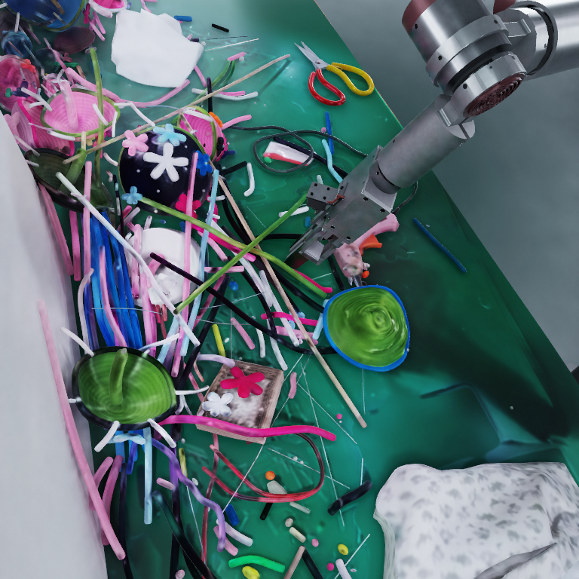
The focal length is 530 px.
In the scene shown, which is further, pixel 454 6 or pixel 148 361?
pixel 148 361

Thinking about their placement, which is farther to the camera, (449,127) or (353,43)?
(353,43)

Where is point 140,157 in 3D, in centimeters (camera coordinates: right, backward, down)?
(-20.7, -73.9, -18.4)

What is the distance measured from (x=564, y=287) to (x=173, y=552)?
1.510 metres

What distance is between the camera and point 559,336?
1562mm

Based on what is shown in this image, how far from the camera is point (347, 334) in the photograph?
2.186 feet

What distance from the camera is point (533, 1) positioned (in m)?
0.496

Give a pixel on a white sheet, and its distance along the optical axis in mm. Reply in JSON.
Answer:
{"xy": [151, 49], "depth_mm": 1004}

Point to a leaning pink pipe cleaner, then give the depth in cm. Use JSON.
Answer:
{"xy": [117, 546], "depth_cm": 53.5}

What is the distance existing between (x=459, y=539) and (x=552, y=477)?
148 millimetres

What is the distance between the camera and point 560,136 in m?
2.050

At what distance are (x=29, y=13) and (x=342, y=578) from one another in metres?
1.091

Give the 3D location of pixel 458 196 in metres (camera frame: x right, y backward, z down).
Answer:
(0.593, -1.858, -0.326)

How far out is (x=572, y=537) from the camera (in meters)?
0.548

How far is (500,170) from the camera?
1.937 meters

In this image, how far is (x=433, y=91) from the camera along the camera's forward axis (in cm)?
217.6

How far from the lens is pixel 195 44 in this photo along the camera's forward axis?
1.026 meters

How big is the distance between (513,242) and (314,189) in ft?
4.335

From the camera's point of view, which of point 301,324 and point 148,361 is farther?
point 301,324

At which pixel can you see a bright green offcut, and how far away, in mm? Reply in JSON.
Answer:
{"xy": [270, 562], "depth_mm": 545}

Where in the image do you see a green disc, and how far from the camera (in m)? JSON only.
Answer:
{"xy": [108, 390], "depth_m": 0.600}
